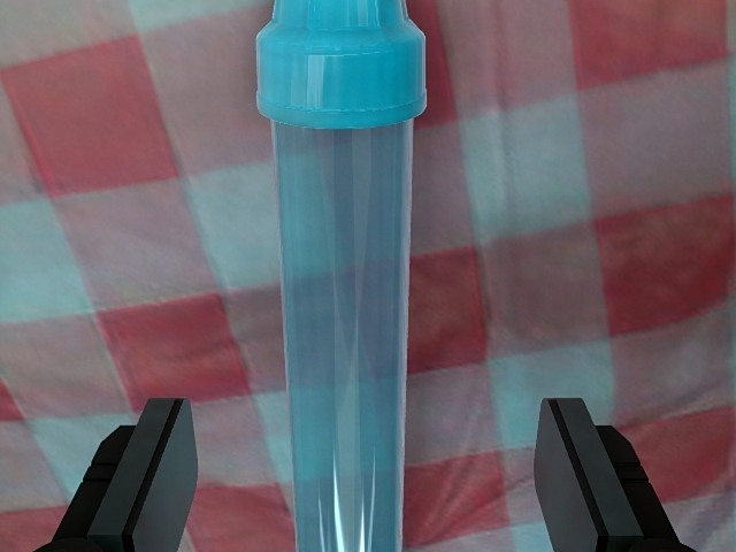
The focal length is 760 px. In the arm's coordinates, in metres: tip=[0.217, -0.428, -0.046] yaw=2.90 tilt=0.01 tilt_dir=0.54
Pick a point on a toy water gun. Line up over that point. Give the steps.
Toy water gun: at (353, 55)
Spot straight below the gripper: (366, 400)
Offset right in the image: about -0.003 m
Offset up in the image: about 0.070 m
Image right, in the arm's axes = (cos(yaw), sin(yaw)) = (cos(2.90), sin(2.90)) = (-0.971, 0.239)
Image up, in the arm's axes = (-sin(yaw), cos(yaw)) = (-0.239, -0.971)
Move = offset right * image right + offset up * image up = -0.003 * (-0.971, 0.239) + 0.070 * (-0.239, -0.971) = (-0.014, -0.069) m
Goal = tip + move = (0.217, -0.428) + (-0.014, -0.069) = (0.203, -0.497) m
Distance to move = sqrt((-0.014)^2 + (-0.069)^2) = 0.070 m
Lined up before moving (within 0.02 m)? 0.070 >= 0.02, so no
